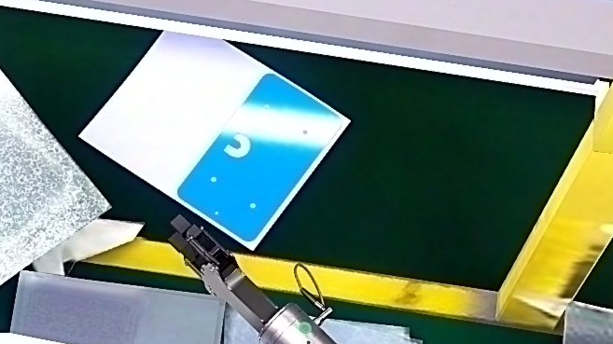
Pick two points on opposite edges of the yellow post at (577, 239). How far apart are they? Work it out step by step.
Actual size: about 7.6 cm
Endpoints: (540, 216), (601, 255)
Size in the image = sqrt((601 - 540)^2 + (255 - 216)^2) = 72 px
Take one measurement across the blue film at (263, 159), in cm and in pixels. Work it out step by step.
Actual size: about 10.9 cm
Endpoints: (223, 129), (296, 184)
Size in the image = sqrt((296 - 223)^2 + (184 - 129)^2) = 91 px
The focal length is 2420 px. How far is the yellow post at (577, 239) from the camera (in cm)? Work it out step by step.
Distance from the camera = focal length * actual size / size in the image = 2420 * 7.6 / 72 = 255.4 cm
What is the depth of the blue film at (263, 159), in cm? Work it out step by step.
Distance from the camera = focal length * actual size / size in the image = 2420 * 10.9 / 91 = 289.9 cm
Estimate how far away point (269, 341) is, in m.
2.600
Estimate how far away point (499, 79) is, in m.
2.346
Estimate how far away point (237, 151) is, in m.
2.854
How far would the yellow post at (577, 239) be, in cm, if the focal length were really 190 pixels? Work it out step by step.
Distance from the camera = focal length * actual size / size in the image = 190 * 7.6 / 72 = 20.1 cm
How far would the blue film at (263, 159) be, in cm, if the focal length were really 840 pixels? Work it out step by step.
Distance from the camera = focal length * actual size / size in the image = 840 * 10.9 / 91 = 100.6 cm
